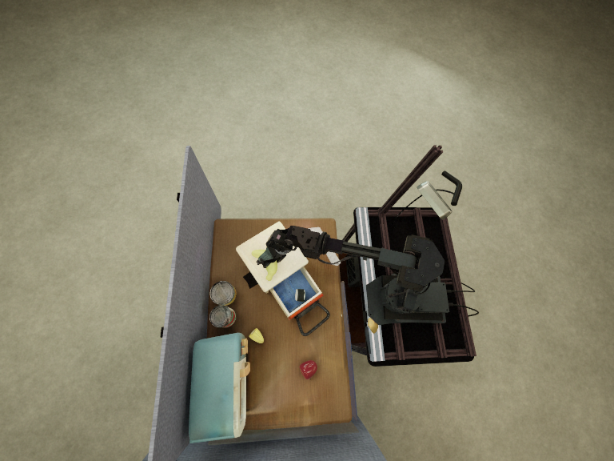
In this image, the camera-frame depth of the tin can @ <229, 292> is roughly 0.79 meters.
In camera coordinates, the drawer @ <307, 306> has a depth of 0.76 meters.
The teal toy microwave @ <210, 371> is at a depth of 0.63 meters.
